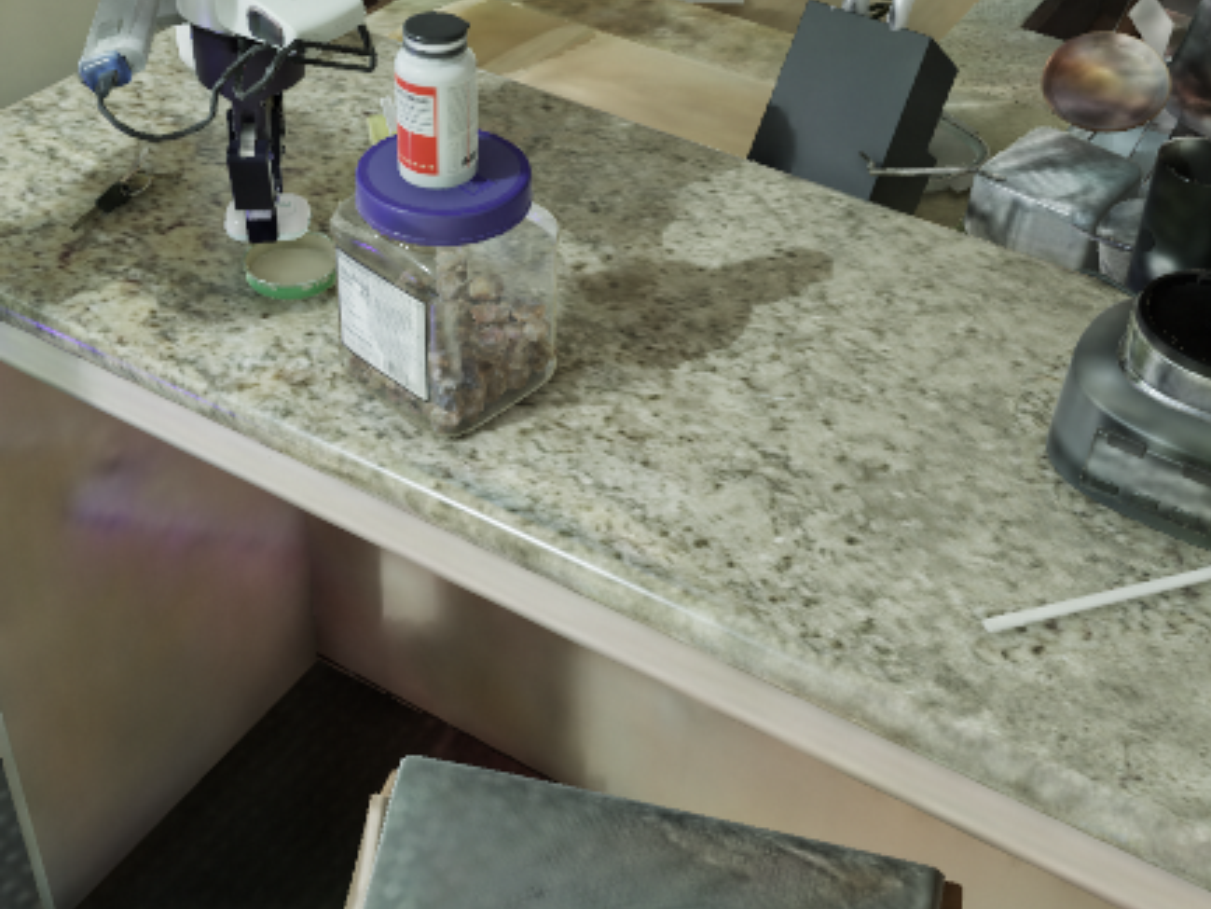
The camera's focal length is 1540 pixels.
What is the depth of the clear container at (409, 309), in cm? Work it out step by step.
True size ≈ 14.8 cm
Opposite edges: (339, 314), (556, 314)
Size in pixels = 556 − 339 = 217 px
Distance = focal length × true size / size in pixels = 1540 × 14.8 / 217 = 105.0 cm
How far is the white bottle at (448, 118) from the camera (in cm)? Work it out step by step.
True size ≈ 5.0 cm
Opposite edges: (397, 118), (478, 118)
Size in pixels = 478 − 397 = 81 px
Distance = focal length × true size / size in pixels = 1540 × 5.0 / 81 = 95.1 cm
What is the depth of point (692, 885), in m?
1.139
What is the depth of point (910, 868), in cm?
119.4
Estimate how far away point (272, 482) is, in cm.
111.5
